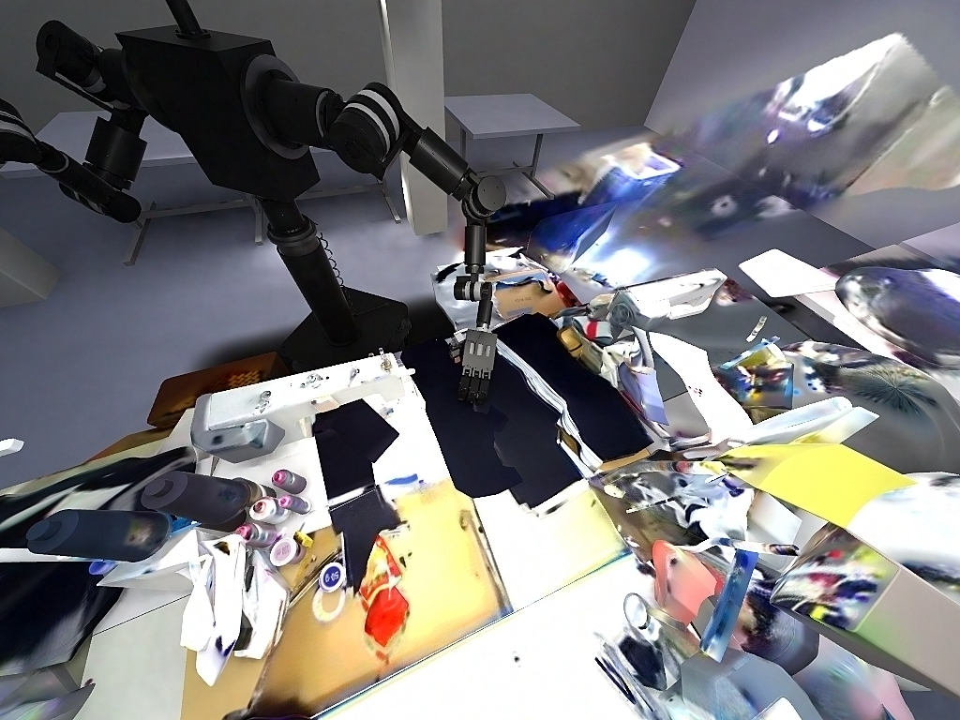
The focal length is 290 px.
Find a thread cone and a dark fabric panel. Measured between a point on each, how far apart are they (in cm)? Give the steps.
Thread cone: pixel (108, 525), depth ≈ 48.7 cm
Dark fabric panel: pixel (438, 378), depth ≈ 113.9 cm
Gap across the image ≈ 50.8 cm
Depth gap = 113.9 - 48.7 = 65.2 cm
Distance = √(gap across the image² + depth gap²) = √(50.8² + 65.2²) = 82.7 cm
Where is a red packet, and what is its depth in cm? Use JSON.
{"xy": [377, 620], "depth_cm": 72.0}
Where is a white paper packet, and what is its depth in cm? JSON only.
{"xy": [271, 592], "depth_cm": 71.2}
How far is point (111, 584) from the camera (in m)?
0.578
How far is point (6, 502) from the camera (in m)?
0.827
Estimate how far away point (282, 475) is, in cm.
79.7
